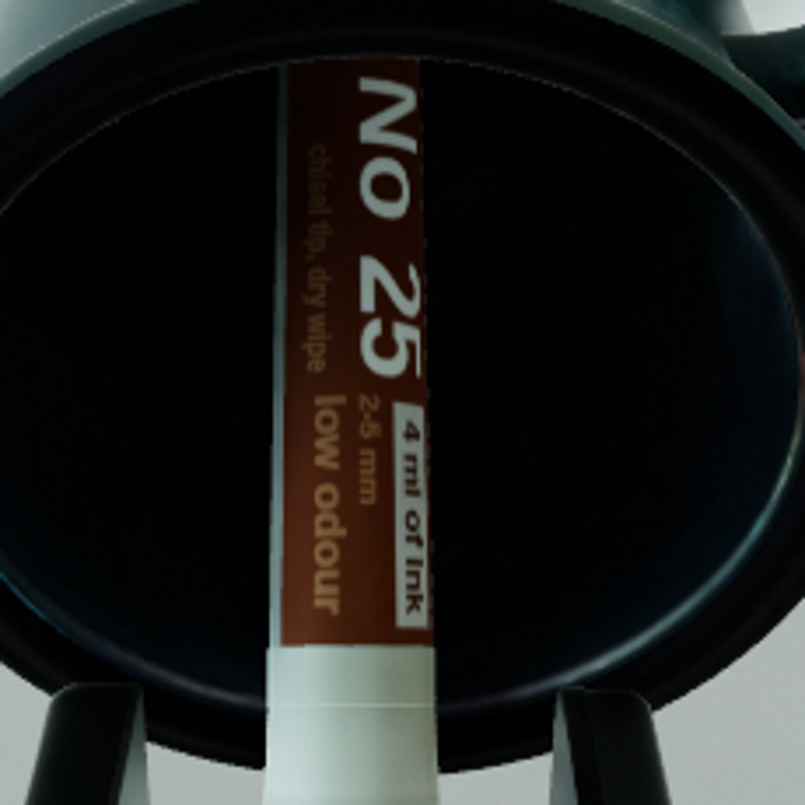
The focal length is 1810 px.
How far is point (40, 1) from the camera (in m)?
0.182
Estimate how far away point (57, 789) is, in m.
0.129
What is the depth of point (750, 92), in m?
0.161
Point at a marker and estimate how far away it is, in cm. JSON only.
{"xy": [351, 477], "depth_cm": 20.0}
